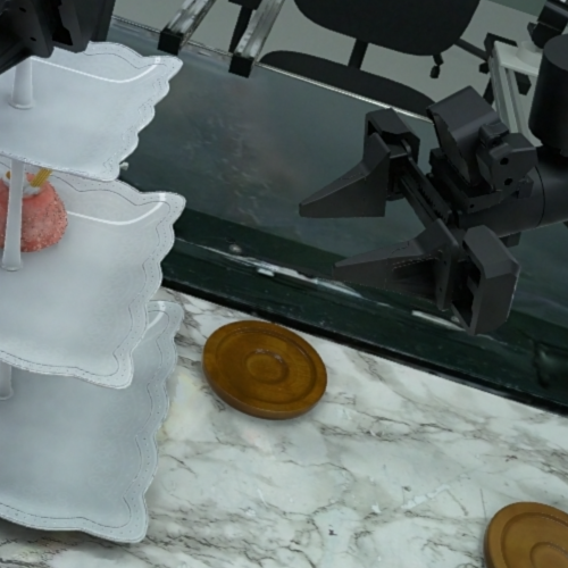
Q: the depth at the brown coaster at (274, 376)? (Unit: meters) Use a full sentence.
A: As far as I can tell, the brown coaster at (274, 376) is 0.698m from the camera.
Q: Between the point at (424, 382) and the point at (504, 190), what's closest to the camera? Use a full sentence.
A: Between the point at (424, 382) and the point at (504, 190), the one closer to the camera is the point at (504, 190).
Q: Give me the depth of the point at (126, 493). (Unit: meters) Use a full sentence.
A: The estimated depth of the point at (126, 493) from the camera is 0.555m.
